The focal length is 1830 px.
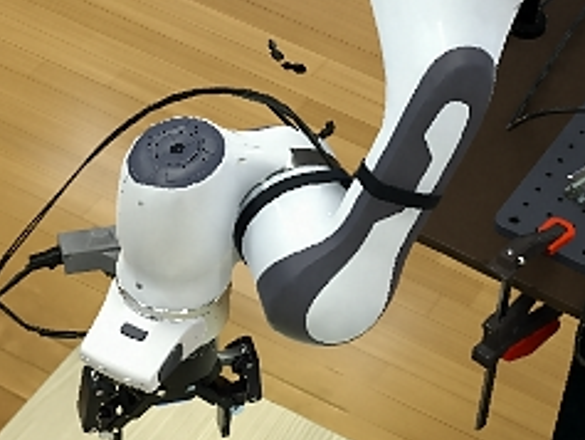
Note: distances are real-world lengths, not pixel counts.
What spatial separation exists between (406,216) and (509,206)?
19.31 inches

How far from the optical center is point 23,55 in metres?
3.204

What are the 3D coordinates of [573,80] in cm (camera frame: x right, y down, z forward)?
(29.7, -14.7, 191.7)

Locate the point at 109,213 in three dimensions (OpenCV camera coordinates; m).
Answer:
(-0.290, -0.010, 2.938)

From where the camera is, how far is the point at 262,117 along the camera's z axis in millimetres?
3134

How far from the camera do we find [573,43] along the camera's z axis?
196.1cm

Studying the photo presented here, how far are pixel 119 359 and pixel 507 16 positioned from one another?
38.7 centimetres

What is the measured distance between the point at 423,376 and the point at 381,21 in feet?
5.016

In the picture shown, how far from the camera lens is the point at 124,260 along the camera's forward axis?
54.26 inches

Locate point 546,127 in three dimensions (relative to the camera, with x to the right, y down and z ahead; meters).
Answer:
(0.260, -0.095, 1.861)

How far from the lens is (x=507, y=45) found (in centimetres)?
195.0

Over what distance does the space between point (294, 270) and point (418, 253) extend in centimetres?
164.3

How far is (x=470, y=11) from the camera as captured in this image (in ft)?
4.045

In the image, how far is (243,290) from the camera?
9.311 ft

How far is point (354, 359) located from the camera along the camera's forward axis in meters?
2.751

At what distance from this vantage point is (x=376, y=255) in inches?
50.92
